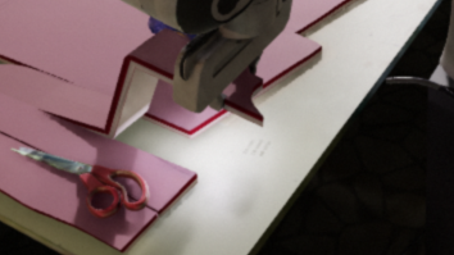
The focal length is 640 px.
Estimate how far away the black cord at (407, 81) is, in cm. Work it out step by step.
Actual span: about 6.9 cm
Endpoints: (386, 79), (439, 84)
Span in pixels = sqrt((439 - 386)^2 + (84 - 79)^2) = 53 px
Distance = focal length * actual span / span in pixels = 640 * 6.9 / 53 = 83.3 cm
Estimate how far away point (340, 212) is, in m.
1.970
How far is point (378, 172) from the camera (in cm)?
208.7
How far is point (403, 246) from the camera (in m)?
1.836
